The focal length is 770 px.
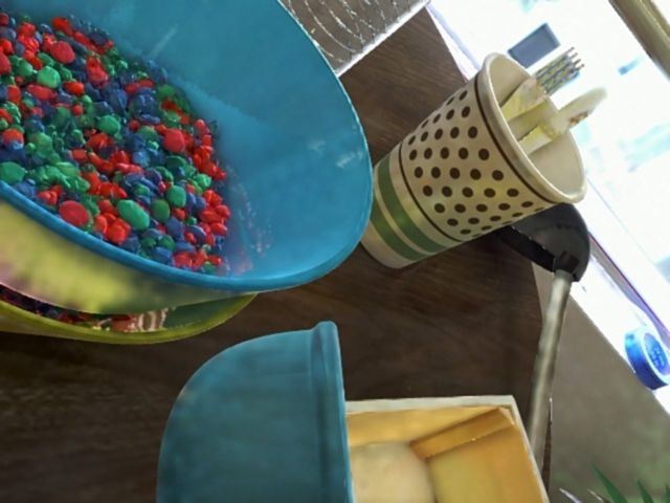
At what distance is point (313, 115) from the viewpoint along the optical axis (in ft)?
0.986

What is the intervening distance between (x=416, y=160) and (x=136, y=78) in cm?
16.2

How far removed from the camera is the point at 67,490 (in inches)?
10.12

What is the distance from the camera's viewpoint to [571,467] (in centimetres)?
130.1

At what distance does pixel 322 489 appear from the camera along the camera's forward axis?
0.117 m

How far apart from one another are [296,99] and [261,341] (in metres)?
0.180

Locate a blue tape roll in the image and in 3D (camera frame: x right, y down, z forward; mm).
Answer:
[640, 349], at (454, 146, 1148)

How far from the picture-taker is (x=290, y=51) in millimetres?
307

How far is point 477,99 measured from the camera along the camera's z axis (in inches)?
15.08

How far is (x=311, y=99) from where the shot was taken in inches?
11.92

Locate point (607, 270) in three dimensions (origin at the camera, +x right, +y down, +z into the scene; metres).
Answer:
(0.440, 0.031, 1.246)

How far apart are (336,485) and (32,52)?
0.217 metres

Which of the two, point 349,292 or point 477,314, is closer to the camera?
point 349,292

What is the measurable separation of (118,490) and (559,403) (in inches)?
42.03

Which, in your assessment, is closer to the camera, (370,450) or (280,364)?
(280,364)

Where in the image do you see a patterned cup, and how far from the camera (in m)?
[458, 182], 0.395 m

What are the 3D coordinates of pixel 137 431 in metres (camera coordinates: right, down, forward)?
(-0.073, 0.067, 0.286)

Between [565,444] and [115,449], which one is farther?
[565,444]

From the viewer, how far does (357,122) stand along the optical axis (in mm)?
292
